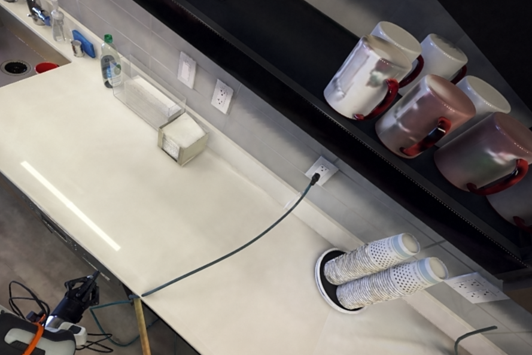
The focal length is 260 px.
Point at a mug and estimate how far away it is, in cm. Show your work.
Position in the image: (492, 150)
Edge pixels: (470, 128), (510, 187)
Span in the image = sqrt((510 - 470)**2 + (187 - 128)**2) = 71 px
Real span ~ 9.5 cm
Depth = focal length * real span / span in the image = 260 * 9.5 / 71 = 34.8 cm
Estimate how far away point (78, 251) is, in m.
0.870
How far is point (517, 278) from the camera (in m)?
0.385
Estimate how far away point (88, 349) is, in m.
1.314
